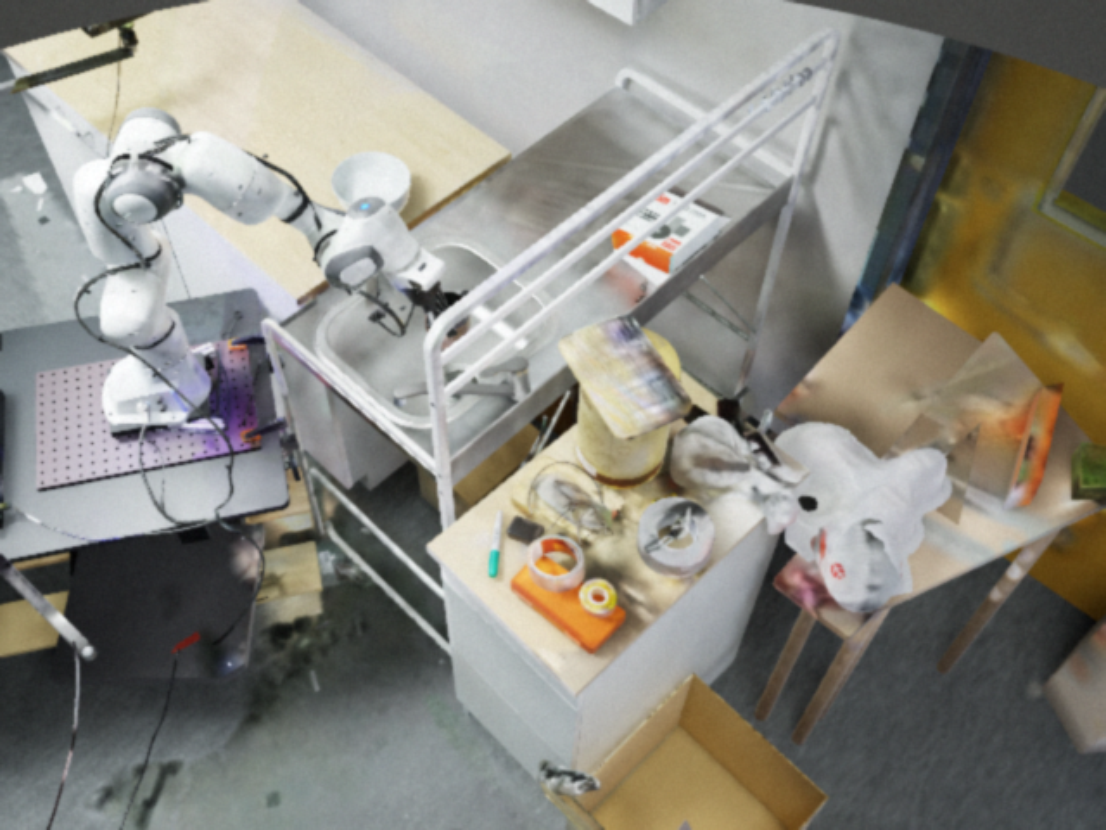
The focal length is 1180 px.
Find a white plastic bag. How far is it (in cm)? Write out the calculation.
Pixel: (856, 529)
Edges: (763, 498), (924, 537)
Apparent span = √((924 − 763)² + (537 − 498)²) = 166 px
Actual span ≈ 33.4 cm
Depth = focal length × actual span ÷ apparent span = 1180 × 33.4 ÷ 166 = 237.4 cm
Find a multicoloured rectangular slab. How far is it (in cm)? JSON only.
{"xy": [610, 377], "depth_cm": 206.6}
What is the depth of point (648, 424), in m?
2.013
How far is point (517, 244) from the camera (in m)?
2.641
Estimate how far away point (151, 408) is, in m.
2.467
